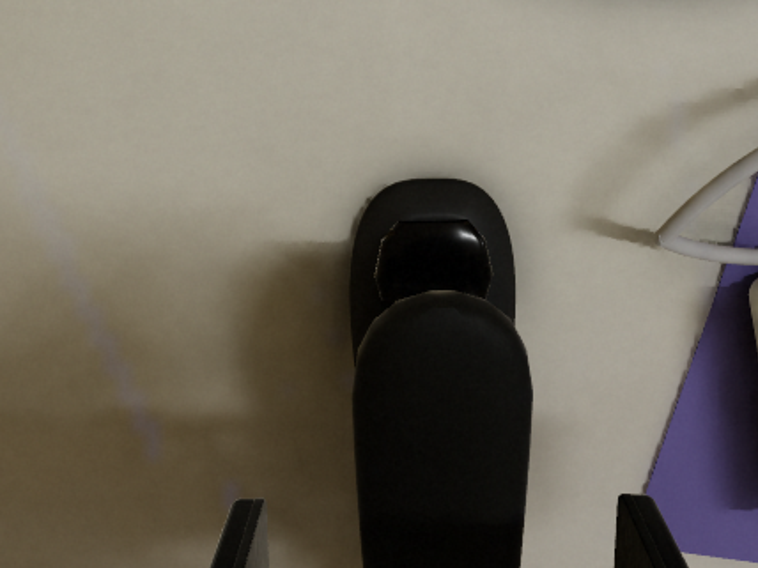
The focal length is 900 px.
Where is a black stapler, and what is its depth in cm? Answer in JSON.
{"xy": [433, 560], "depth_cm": 16.9}
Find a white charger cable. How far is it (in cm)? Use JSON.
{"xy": [719, 183], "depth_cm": 16.6}
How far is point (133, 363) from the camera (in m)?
0.218
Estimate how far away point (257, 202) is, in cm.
20.2
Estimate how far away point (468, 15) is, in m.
0.185
